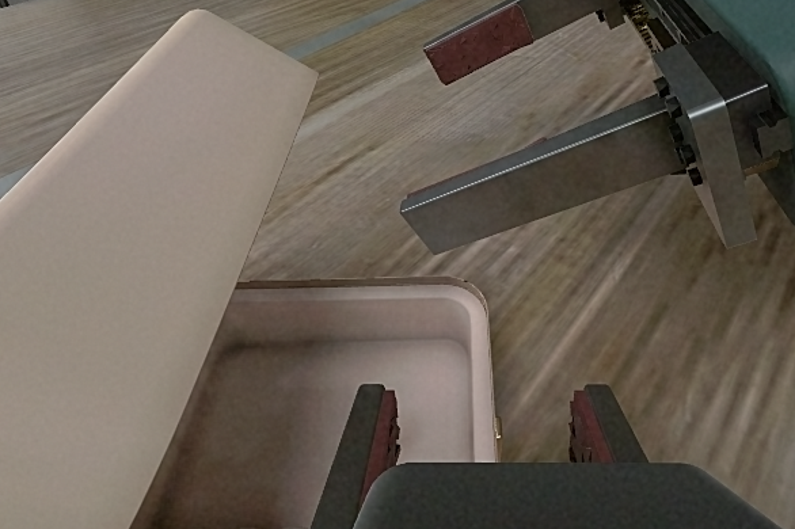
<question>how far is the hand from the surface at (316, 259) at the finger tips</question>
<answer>About 11.8 cm straight-line.</answer>
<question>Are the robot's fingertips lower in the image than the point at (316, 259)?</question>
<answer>Yes.</answer>
